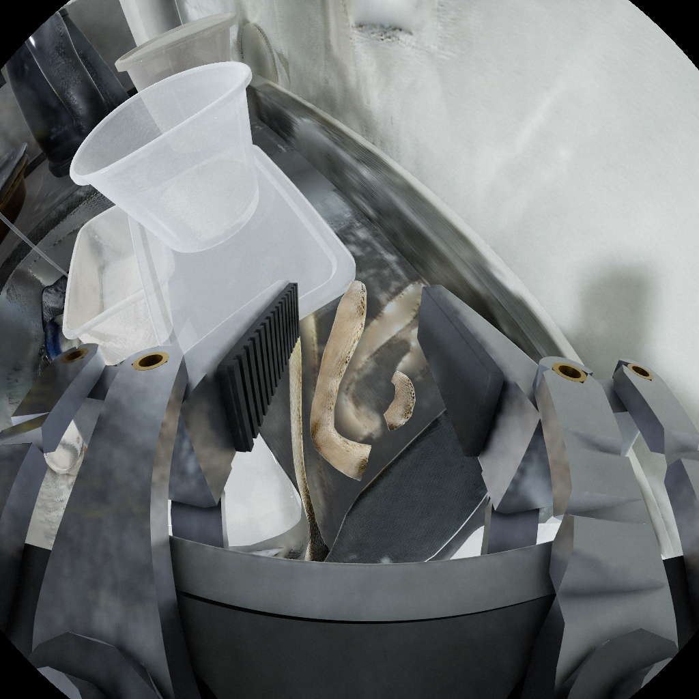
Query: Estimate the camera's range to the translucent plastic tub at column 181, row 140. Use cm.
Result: 9.8 cm
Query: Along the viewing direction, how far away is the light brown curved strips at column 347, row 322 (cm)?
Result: 15.0 cm
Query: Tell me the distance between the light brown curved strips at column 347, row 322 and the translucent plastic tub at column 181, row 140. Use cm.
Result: 11.7 cm
